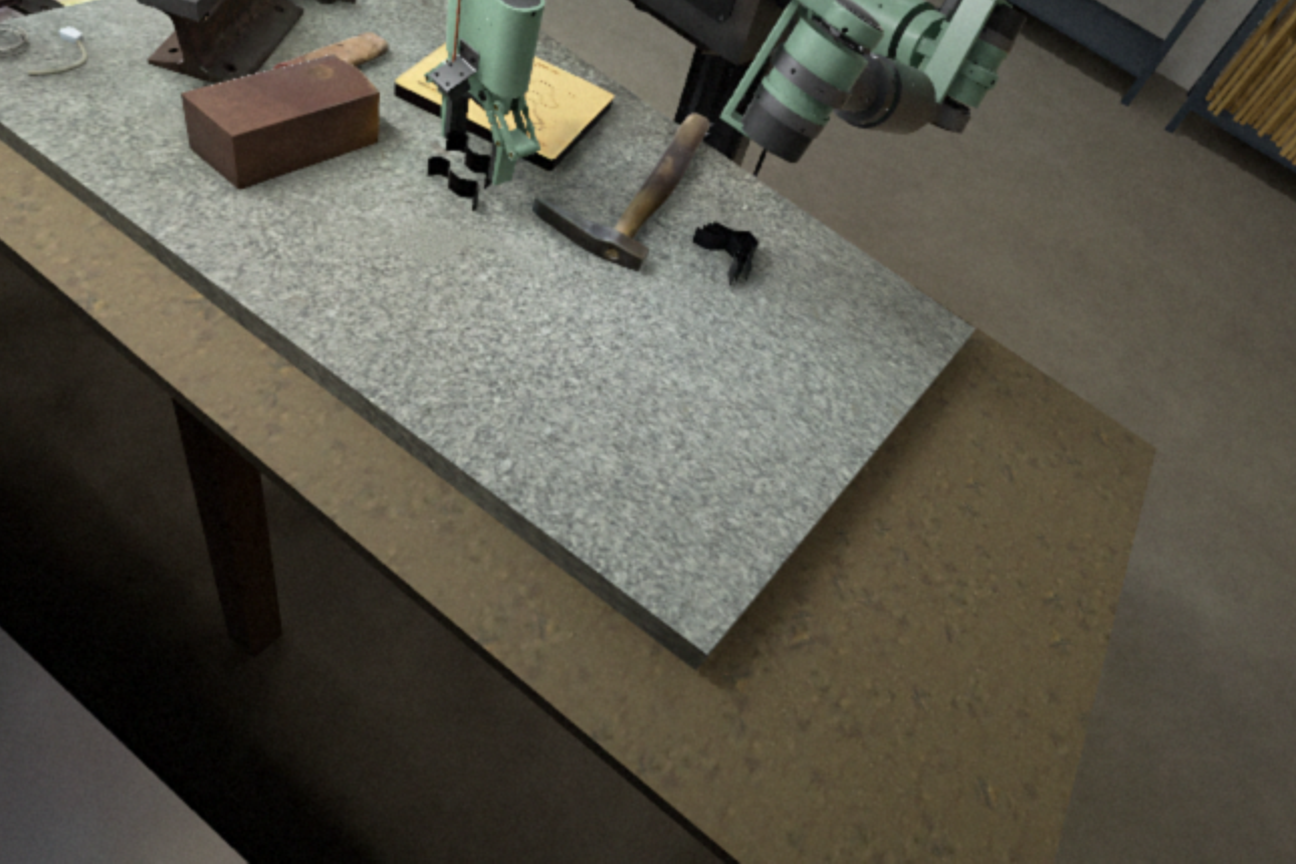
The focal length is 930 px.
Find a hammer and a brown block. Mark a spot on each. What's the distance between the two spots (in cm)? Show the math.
Hammer: pixel (573, 228), depth ≈ 97.3 cm
Brown block: pixel (318, 109), depth ≈ 90.4 cm
Offset in the image plane ≈ 25.9 cm
Depth offset = 97.3 - 90.4 = 6.9 cm
Distance = √(offset in the image plane² + depth offset²) = √(25.9² + 6.9²) = 26.8 cm
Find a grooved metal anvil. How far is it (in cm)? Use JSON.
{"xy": [211, 21], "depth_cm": 96.6}
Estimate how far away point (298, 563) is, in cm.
163.2
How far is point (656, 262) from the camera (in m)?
1.01
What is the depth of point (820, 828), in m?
0.71
